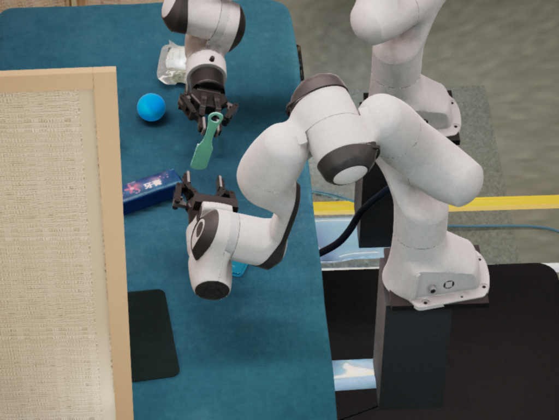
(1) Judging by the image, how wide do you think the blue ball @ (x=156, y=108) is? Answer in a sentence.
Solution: The blue ball @ (x=156, y=108) measures 0.06 meters across.
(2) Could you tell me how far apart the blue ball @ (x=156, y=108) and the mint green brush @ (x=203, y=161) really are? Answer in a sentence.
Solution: The distance from the blue ball @ (x=156, y=108) to the mint green brush @ (x=203, y=161) is 0.28 meters.
